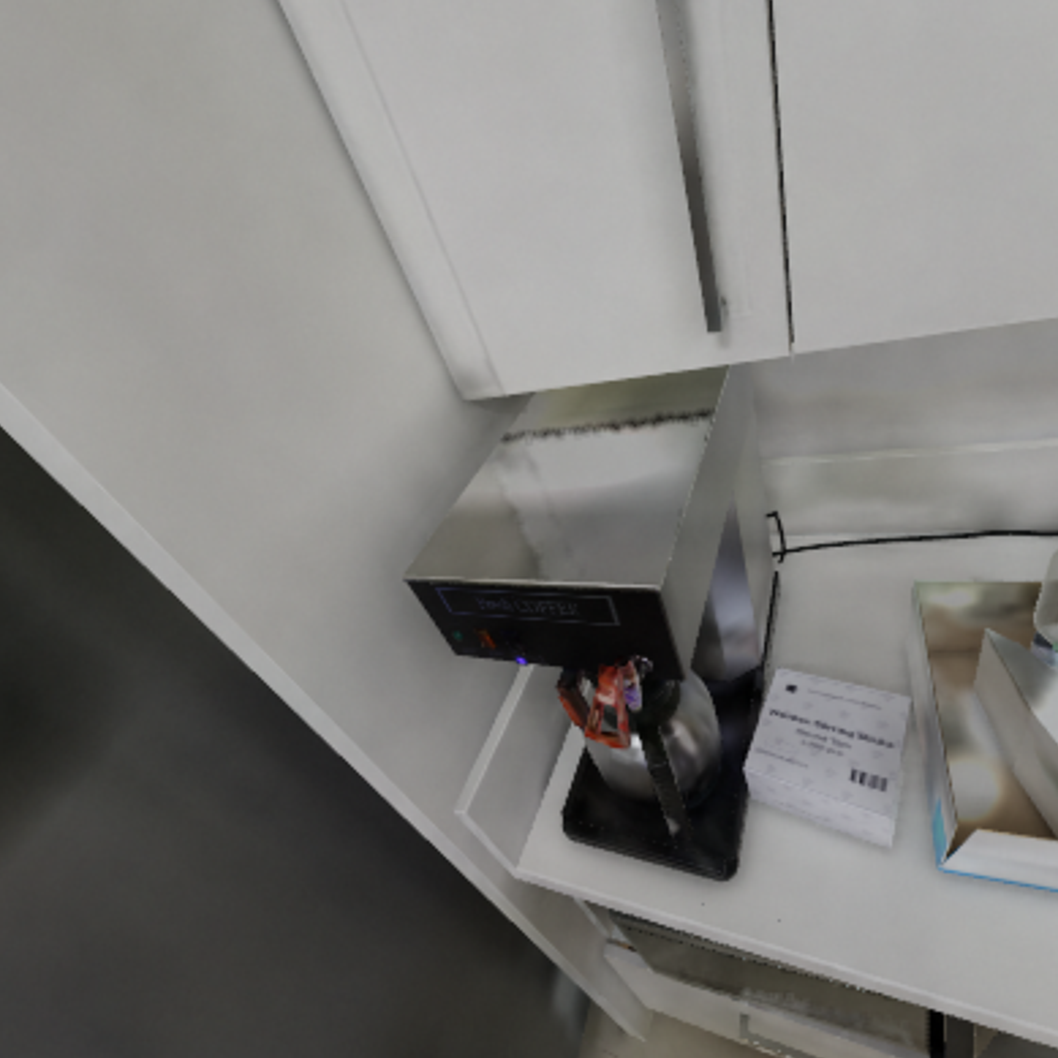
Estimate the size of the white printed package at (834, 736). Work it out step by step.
Real size ≈ 16.0 cm
Edges: (813, 821), (848, 683)
Size in the image = √((848 − 813)² + (821 − 683)²) = 142 px
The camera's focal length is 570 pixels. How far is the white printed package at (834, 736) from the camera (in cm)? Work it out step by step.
Distance = focal length × real size / size in the image = 570 × 16.0 / 142 = 64.2 cm
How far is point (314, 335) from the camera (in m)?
0.462
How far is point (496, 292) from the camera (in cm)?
53.3
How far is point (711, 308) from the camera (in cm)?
44.5
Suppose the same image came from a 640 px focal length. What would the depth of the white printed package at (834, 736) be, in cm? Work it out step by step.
Distance = focal length × real size / size in the image = 640 × 16.0 / 142 = 72.1 cm
